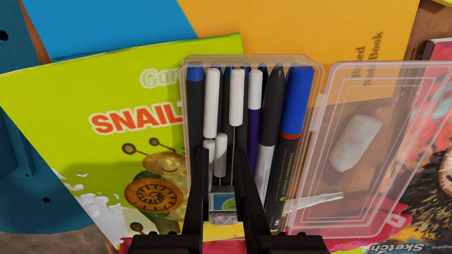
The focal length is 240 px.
the violet felt pen located at (256, 107) along-axis distance ahead of gripper - 9 mm
fingertips → the surface at (173, 159) - 52 mm
required lateral move for the violet felt pen located at (256, 107) - right
